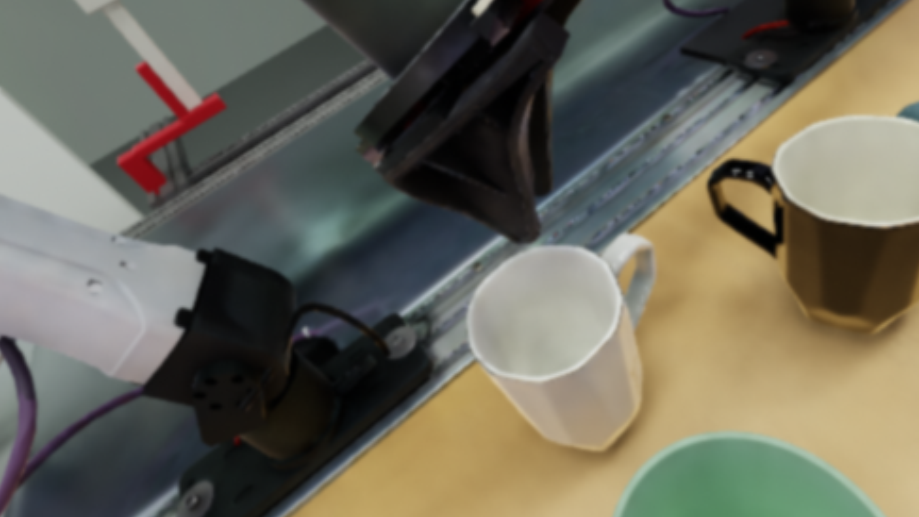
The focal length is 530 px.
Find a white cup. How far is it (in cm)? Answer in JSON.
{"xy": [580, 327], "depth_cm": 34.6}
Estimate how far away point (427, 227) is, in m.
0.54
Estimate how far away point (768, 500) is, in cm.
20.6
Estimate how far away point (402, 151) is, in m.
0.21
